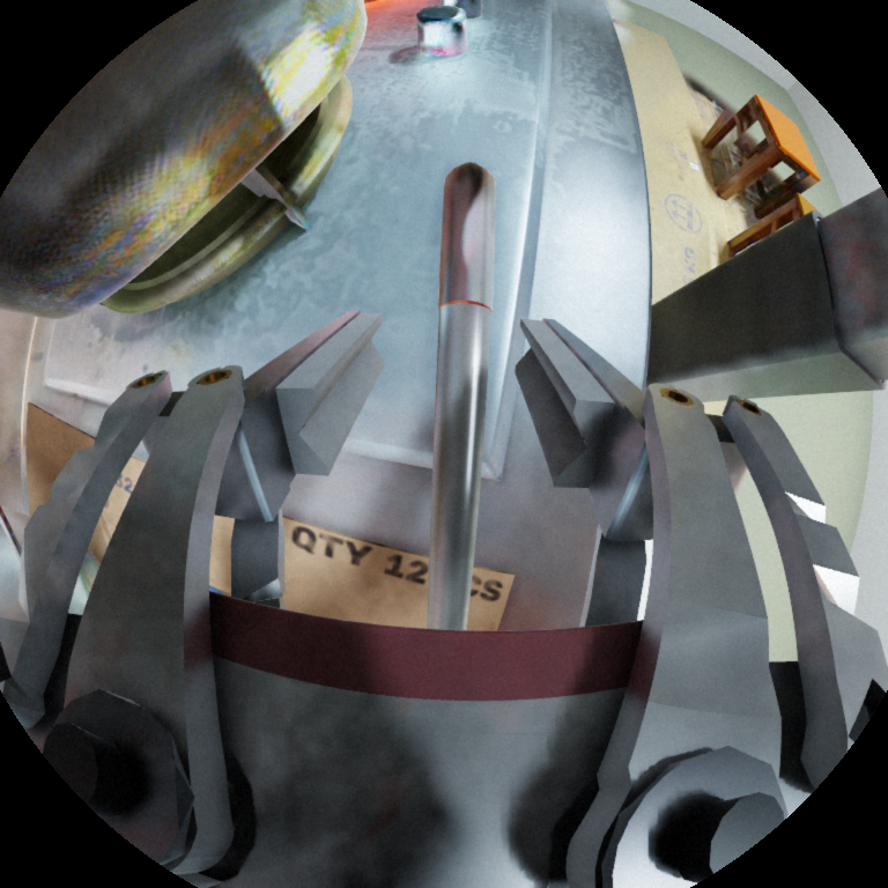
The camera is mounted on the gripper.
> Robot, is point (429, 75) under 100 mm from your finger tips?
no
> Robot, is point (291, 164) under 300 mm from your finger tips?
yes
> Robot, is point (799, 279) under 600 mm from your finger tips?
yes
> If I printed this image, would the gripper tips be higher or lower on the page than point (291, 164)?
lower
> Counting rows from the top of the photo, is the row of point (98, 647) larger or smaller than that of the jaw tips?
larger
